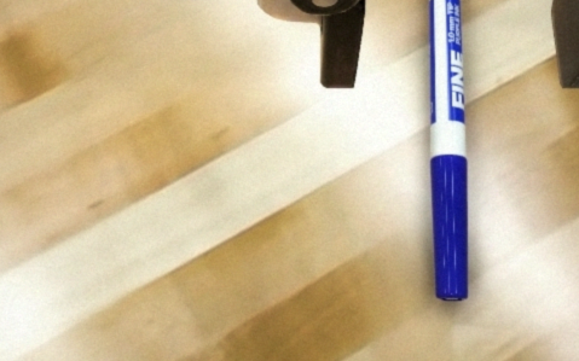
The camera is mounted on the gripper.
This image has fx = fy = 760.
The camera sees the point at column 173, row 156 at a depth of 26.3cm.
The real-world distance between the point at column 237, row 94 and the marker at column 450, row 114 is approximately 7.4cm.
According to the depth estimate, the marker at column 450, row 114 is 25.3cm from the camera.
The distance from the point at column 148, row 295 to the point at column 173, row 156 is 4.7cm.
